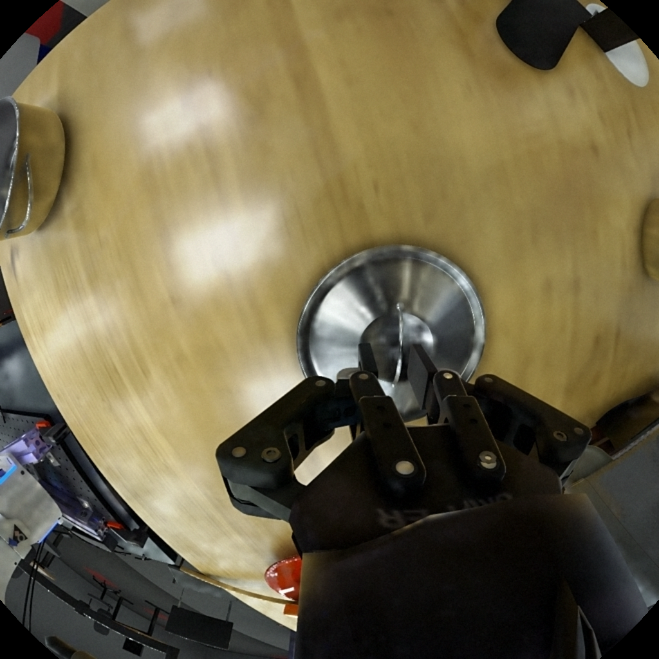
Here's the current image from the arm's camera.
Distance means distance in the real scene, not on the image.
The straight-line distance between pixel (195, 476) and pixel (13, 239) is 30.2 cm.
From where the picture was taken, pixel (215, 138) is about 13.8 cm away.
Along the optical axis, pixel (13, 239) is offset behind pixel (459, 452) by 7.9 cm.
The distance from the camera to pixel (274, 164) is 14.4 cm.
